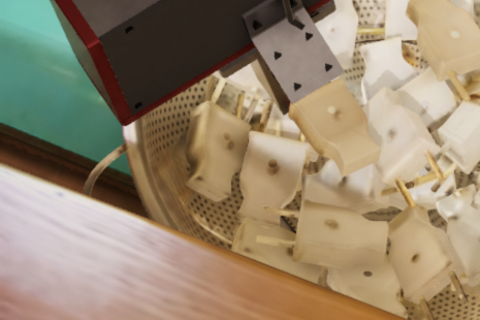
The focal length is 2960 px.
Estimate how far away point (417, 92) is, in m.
1.406
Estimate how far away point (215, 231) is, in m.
1.397
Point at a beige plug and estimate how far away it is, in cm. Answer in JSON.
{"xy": [320, 119], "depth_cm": 136.0}
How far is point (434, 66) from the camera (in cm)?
140.1
